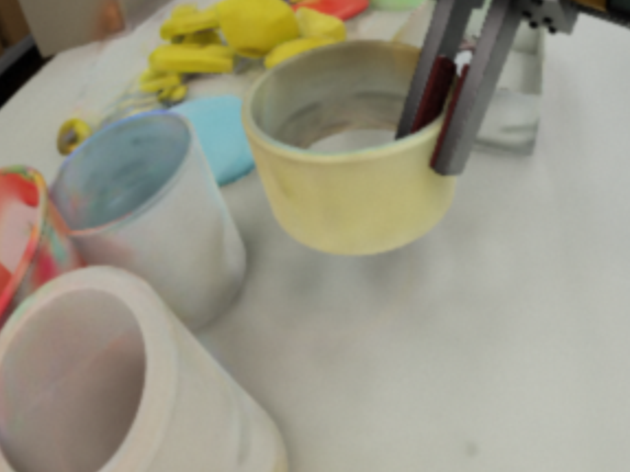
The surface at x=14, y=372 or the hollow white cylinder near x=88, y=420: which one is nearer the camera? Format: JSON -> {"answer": "surface at x=14, y=372"}
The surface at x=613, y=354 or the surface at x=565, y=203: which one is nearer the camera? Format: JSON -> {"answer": "surface at x=613, y=354"}
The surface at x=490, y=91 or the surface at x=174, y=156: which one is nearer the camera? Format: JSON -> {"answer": "surface at x=490, y=91"}
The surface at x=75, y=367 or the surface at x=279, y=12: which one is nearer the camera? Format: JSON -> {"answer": "surface at x=75, y=367"}
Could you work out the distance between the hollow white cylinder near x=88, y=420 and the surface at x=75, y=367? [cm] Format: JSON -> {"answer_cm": 2.8}
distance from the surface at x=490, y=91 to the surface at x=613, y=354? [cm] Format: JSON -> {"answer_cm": 16.4}
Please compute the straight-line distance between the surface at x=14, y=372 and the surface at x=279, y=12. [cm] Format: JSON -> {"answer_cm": 40.6}
